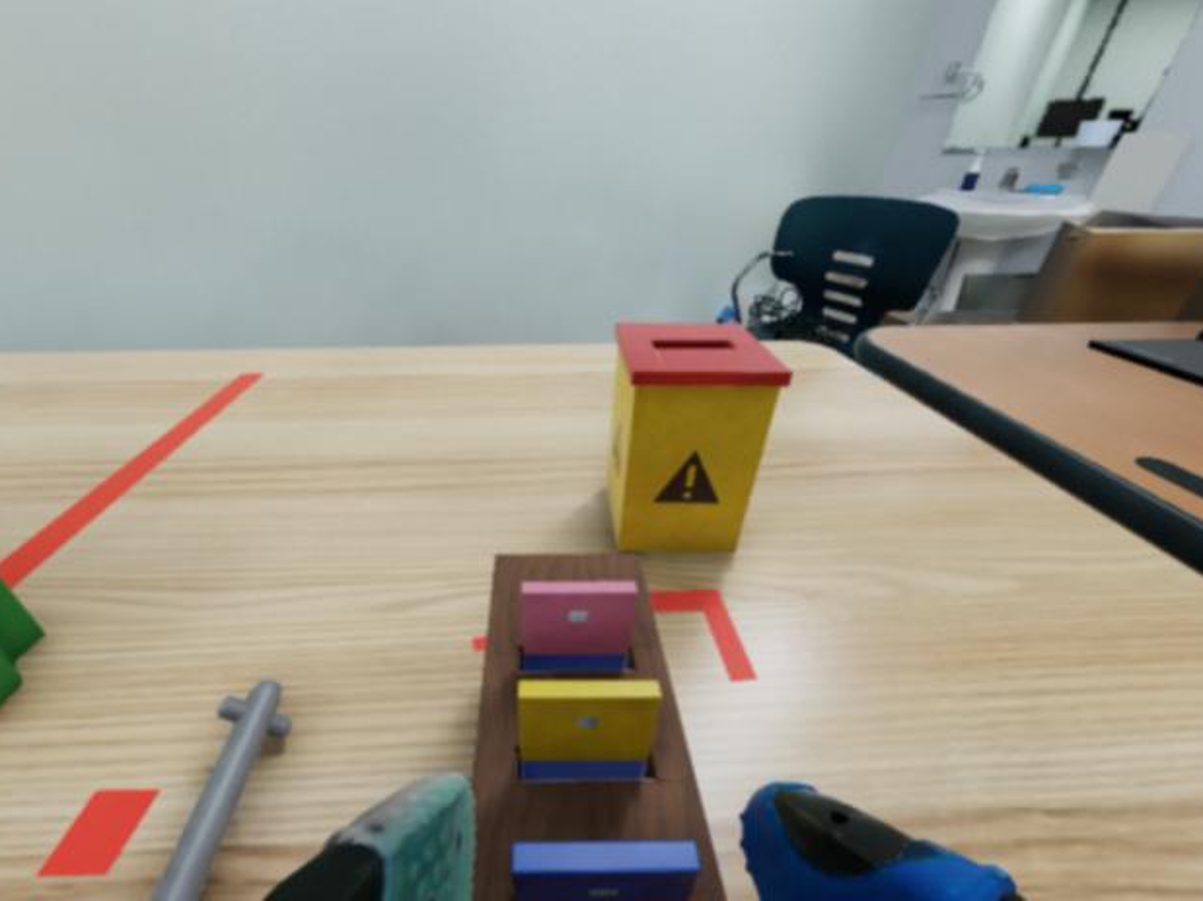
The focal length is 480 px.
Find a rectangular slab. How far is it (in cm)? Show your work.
Location: (584, 730)
Edge pixels: (520, 730), (653, 730)
Size in pixels = 653 - 520 = 133 px
True size ≈ 2.6 cm
Depth = focal length * true size / size in pixels = 480 * 2.6 / 133 = 9.4 cm
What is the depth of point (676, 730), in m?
0.106
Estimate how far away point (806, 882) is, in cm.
6.1
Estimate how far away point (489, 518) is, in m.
0.251
